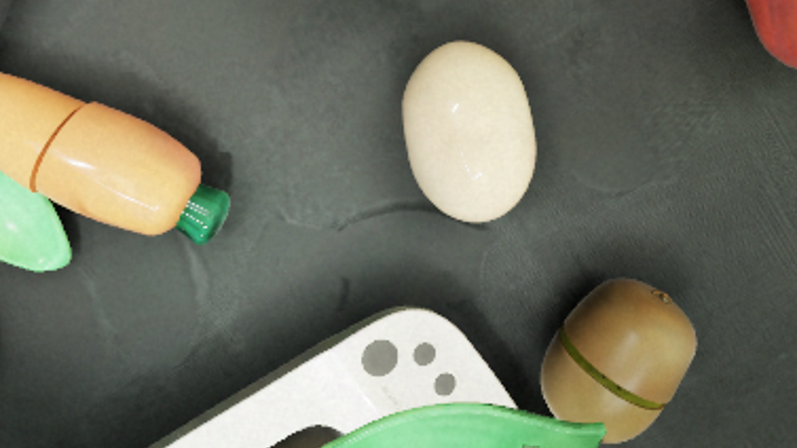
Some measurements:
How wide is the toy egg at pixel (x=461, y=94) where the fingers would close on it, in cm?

About 4.2 cm

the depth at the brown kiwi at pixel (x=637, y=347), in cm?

About 23.5 cm

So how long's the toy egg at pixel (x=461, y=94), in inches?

About 2.3 in

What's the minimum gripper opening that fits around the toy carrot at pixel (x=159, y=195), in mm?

About 34 mm

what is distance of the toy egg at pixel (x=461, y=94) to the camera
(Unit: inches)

About 8.4 in

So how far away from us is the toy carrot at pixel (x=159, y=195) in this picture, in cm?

About 22.1 cm

